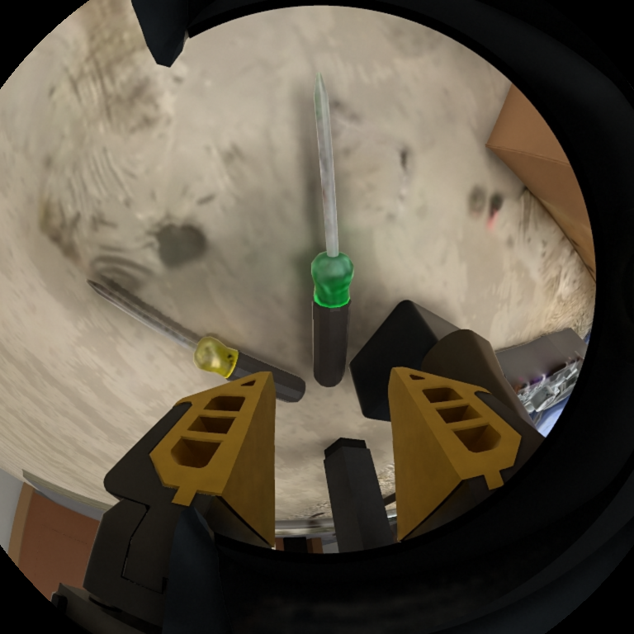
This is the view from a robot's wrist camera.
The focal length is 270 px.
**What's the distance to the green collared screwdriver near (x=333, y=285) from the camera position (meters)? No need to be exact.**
0.14 m

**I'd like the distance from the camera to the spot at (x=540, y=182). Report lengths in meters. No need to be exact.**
0.11 m

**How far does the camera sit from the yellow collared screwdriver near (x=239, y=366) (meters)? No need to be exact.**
0.18 m

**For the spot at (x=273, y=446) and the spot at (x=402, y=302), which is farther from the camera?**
the spot at (x=402, y=302)

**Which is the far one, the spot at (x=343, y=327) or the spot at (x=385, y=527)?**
the spot at (x=385, y=527)

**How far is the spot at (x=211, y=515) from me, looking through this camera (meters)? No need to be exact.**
0.03 m

